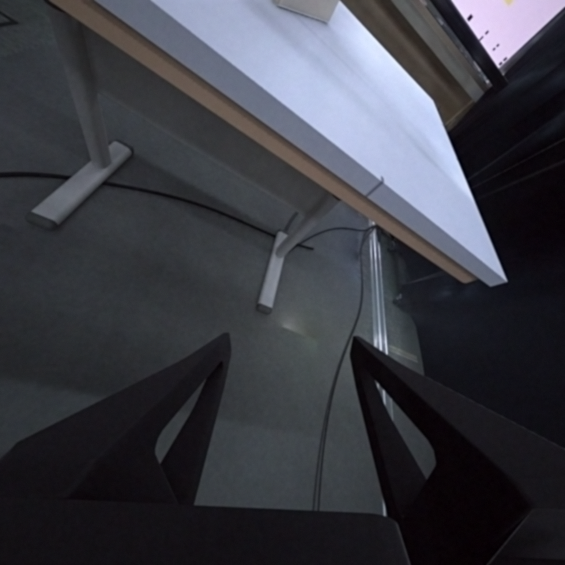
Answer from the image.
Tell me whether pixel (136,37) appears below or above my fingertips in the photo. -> above
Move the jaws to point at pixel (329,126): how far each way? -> 27 mm right and 116 mm up
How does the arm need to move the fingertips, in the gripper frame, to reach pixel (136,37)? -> 94 mm left, 156 mm up and 85 mm forward
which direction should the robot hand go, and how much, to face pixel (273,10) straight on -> 19 mm left and 221 mm up
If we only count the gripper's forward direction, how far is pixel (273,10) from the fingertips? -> 193 mm
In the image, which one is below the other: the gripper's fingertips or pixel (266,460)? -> pixel (266,460)
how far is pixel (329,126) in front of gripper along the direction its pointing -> 103 mm
